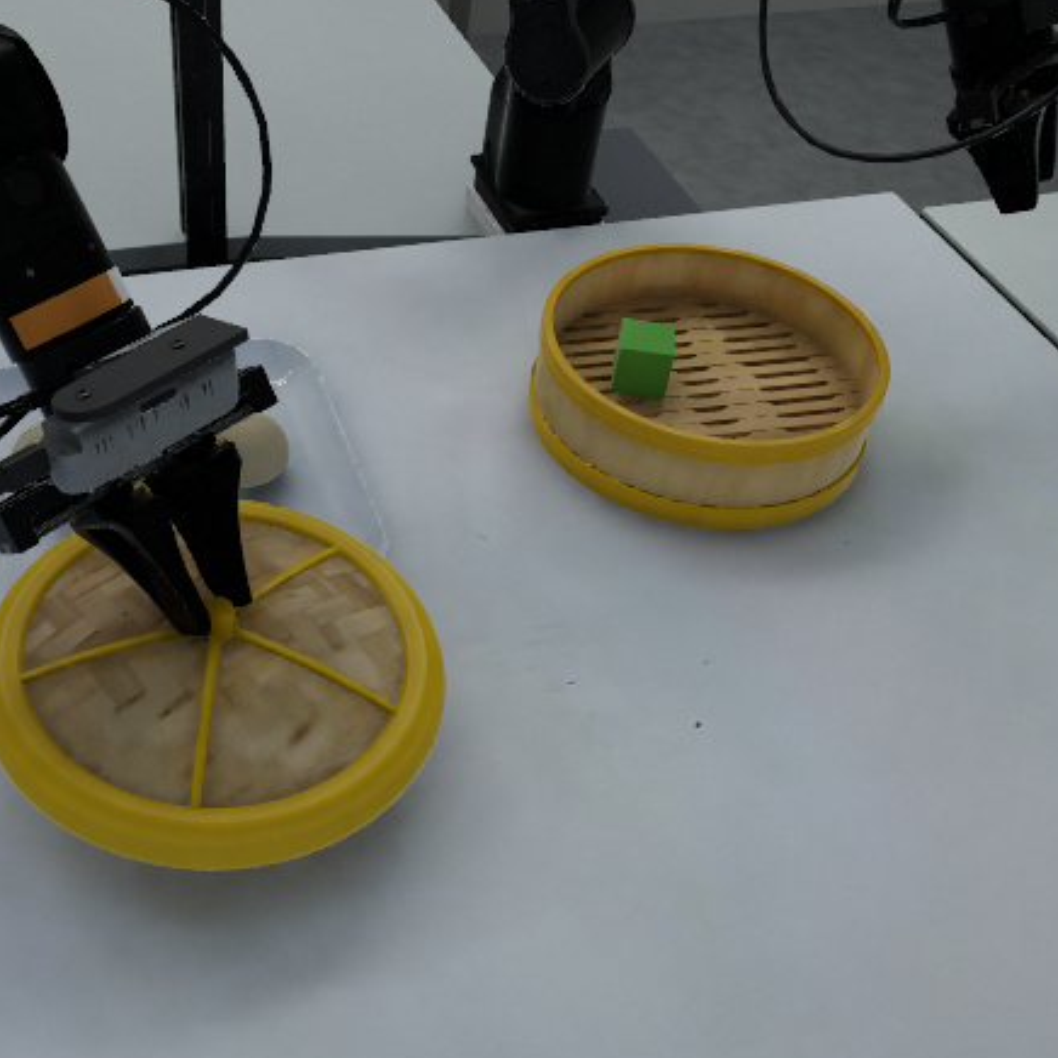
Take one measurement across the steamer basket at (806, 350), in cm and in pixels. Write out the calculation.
Physical size ≈ 19.5 cm
Edges: (538, 353), (873, 419)
Size in pixels = √((873 − 538)² + (419 − 353)²) = 341 px
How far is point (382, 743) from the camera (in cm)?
62.1
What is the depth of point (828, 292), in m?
0.890
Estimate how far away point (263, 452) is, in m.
0.790
